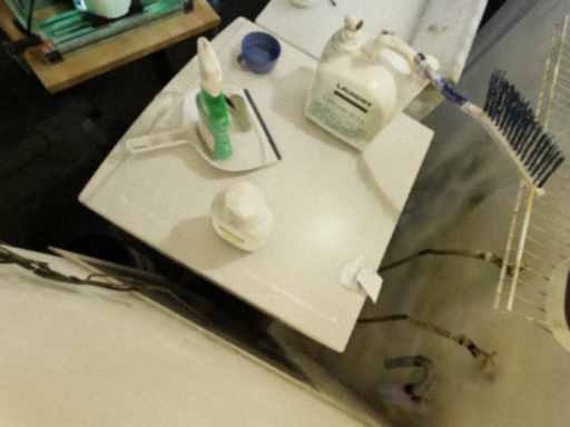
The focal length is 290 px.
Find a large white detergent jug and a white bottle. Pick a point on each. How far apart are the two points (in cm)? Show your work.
Large white detergent jug: pixel (355, 82), depth ≈ 60.0 cm
White bottle: pixel (256, 235), depth ≈ 51.5 cm
Offset in the image plane ≈ 37.3 cm
Depth offset = 60.0 - 51.5 = 8.5 cm
Total distance = sqrt(offset in the image plane^2 + depth offset^2) = sqrt(37.3^2 + 8.5^2) = 38.3 cm
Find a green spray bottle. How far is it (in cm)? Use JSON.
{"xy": [218, 146], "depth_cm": 65.2}
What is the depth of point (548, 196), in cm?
69.6
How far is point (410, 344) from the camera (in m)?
0.903
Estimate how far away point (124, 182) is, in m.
0.646
